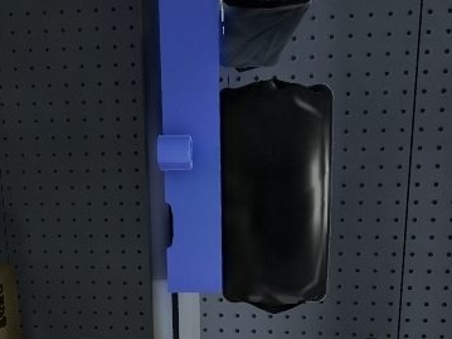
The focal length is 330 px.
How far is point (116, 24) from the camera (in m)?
0.465
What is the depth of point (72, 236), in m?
0.511
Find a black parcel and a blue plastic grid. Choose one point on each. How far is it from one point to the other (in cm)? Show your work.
Black parcel: pixel (257, 231), depth ≈ 17.7 cm
Blue plastic grid: pixel (192, 260), depth ≈ 17.9 cm
Difference in the image plane ≈ 3.9 cm
Depth difference = 17.9 - 17.7 = 0.2 cm
Distance = √(difference in the image plane² + depth difference²) = √(3.9² + 0.2²) = 3.9 cm
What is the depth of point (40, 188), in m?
0.504
